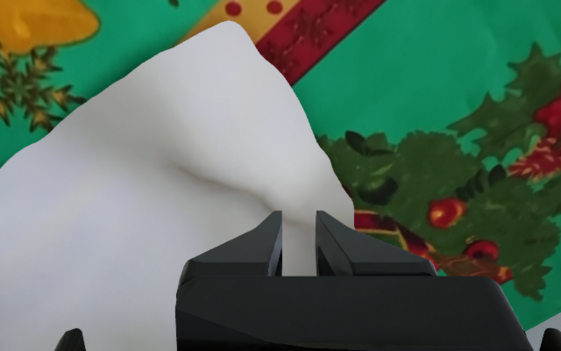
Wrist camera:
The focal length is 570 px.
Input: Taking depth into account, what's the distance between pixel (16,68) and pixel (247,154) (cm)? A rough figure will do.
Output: 10 cm
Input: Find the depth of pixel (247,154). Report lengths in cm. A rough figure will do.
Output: 25 cm
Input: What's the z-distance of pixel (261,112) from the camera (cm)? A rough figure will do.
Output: 24 cm
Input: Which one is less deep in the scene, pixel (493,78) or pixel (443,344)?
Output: pixel (443,344)
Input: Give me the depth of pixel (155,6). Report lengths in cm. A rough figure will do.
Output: 23 cm
